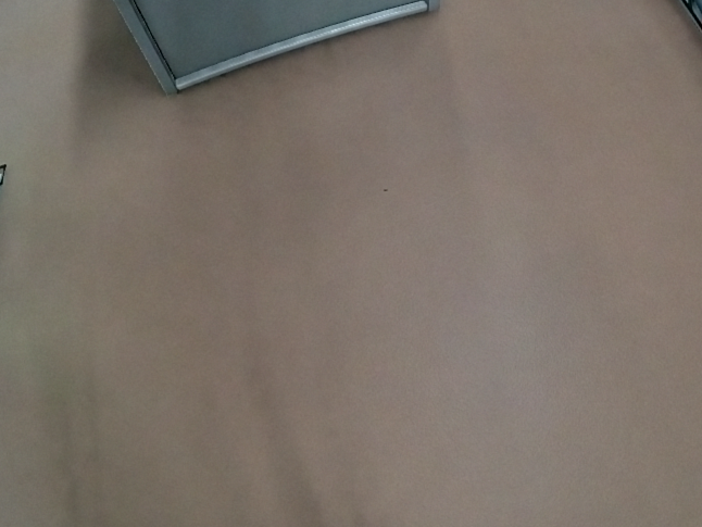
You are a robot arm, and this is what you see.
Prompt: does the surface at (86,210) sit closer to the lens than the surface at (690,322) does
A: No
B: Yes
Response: A: No

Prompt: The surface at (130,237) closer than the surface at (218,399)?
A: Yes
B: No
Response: B: No

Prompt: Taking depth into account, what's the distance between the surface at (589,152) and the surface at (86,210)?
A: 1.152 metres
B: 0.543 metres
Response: B: 0.543 metres

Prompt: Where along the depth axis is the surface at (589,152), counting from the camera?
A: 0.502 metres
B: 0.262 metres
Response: A: 0.502 metres

